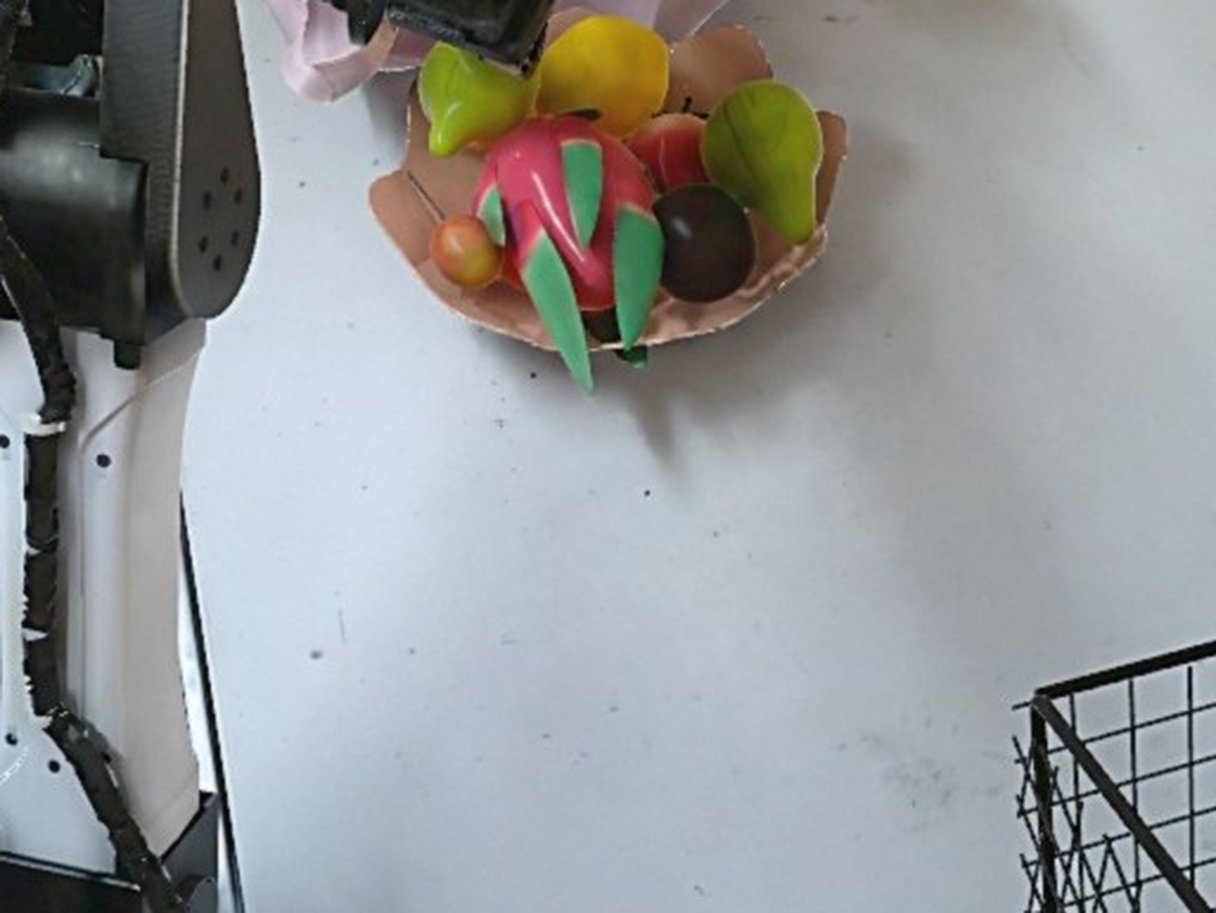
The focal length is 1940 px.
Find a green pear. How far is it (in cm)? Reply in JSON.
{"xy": [769, 122], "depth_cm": 98.3}
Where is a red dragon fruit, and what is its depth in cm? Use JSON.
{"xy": [581, 240], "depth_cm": 95.2}
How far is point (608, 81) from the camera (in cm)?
103.0
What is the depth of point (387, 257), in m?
1.063
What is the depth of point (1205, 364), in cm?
99.6
